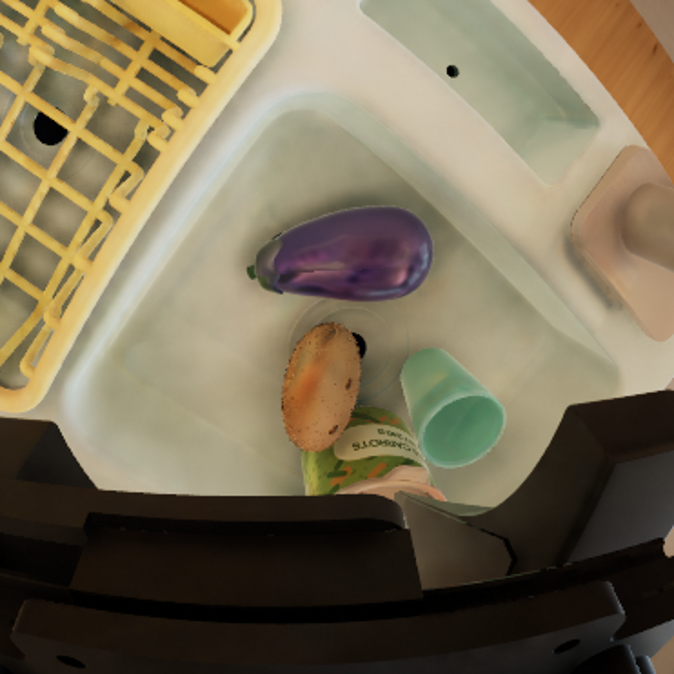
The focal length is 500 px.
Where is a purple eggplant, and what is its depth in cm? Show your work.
Location: (333, 247)
Edges: (256, 253), (434, 253)
Apparent span = 434 - 256 = 178 px
Actual span ≈ 7.1 cm
Depth = focal length * actual span / apparent span = 500 * 7.1 / 178 = 19.9 cm
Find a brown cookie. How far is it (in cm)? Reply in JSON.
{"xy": [307, 389], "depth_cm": 19.5}
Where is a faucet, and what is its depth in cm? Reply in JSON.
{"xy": [624, 275], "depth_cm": 16.7}
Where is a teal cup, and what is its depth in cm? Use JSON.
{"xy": [449, 409], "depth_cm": 23.6}
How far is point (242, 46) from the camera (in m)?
0.131
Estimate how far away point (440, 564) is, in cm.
9.8
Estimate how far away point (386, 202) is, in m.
0.216
